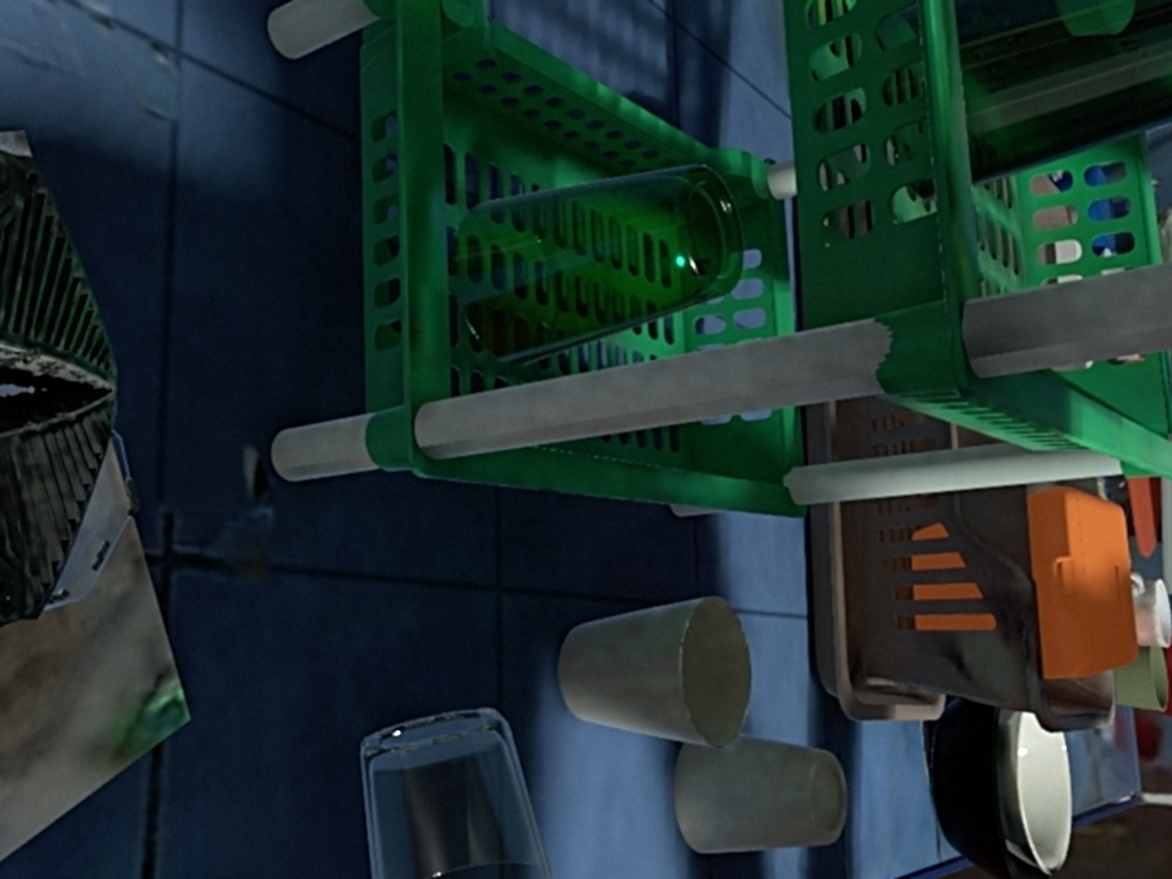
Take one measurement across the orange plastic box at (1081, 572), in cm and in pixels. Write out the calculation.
True size ≈ 11.7 cm
Edges: (1072, 487), (1092, 674)
Size in pixels = √((1092 - 1072)² + (674 - 487)²) = 188 px
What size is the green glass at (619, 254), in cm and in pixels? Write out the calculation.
True size ≈ 13.3 cm
Edges: (456, 295), (740, 224)
Size in pixels = √((740 - 456)² + (295 - 224)²) = 293 px
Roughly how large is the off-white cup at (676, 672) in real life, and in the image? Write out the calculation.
True size ≈ 10.1 cm
Edges: (558, 672), (751, 672)
Size in pixels = 751 - 558 = 193 px
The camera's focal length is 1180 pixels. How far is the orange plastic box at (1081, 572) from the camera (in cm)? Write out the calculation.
Depth = focal length × true size / size in pixels = 1180 × 11.7 / 188 = 73.4 cm
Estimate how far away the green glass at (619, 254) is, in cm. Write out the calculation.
Depth = focal length × true size / size in pixels = 1180 × 13.3 / 293 = 53.6 cm
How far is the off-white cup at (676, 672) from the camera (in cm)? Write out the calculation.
Depth = focal length × true size / size in pixels = 1180 × 10.1 / 193 = 61.8 cm
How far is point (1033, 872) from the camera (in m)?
1.032
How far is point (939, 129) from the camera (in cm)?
32.3
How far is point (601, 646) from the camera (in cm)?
60.2
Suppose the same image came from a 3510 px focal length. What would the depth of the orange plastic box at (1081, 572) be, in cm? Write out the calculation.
Depth = focal length × true size / size in pixels = 3510 × 11.7 / 188 = 218.4 cm
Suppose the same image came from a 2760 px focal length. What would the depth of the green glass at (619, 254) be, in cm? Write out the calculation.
Depth = focal length × true size / size in pixels = 2760 × 13.3 / 293 = 125.3 cm
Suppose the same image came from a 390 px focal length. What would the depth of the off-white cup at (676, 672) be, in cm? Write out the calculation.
Depth = focal length × true size / size in pixels = 390 × 10.1 / 193 = 20.4 cm
